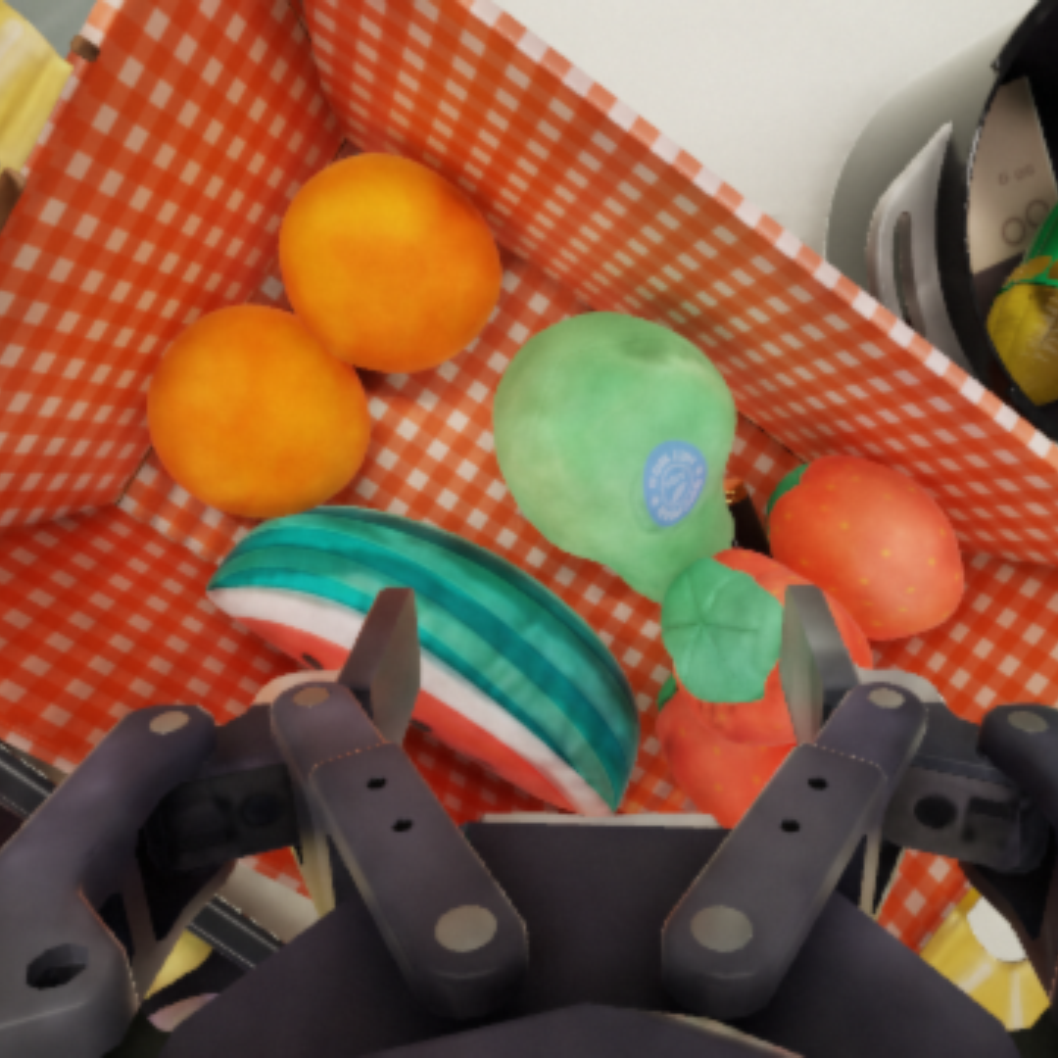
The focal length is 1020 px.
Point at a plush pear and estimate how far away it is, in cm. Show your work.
Location: (565, 424)
Opposite edges: (540, 533), (710, 363)
Size in pixels = sqrt((710 - 540)**2 + (533 - 363)**2) = 240 px
Real size ~ 6.0 cm
Distance = focal length * real size / size in pixels = 1020 * 6.0 / 240 = 25.5 cm
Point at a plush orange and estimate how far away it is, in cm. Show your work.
Location: (213, 386)
Opposite edges: (173, 343), (337, 490)
Size in pixels = sqrt((337 - 173)**2 + (490 - 343)**2) = 220 px
Real size ~ 5.5 cm
Distance = focal length * real size / size in pixels = 1020 * 5.5 / 220 = 25.5 cm
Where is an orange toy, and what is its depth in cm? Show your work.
Location: (395, 245)
Opposite edges: (305, 183), (466, 344)
Size in pixels = sqrt((466 - 305)**2 + (344 - 183)**2) = 228 px
Real size ~ 5.6 cm
Distance = focal length * real size / size in pixels = 1020 * 5.6 / 228 = 25.1 cm
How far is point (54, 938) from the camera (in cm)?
10.4
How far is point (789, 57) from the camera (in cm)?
30.1
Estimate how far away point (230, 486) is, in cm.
26.0
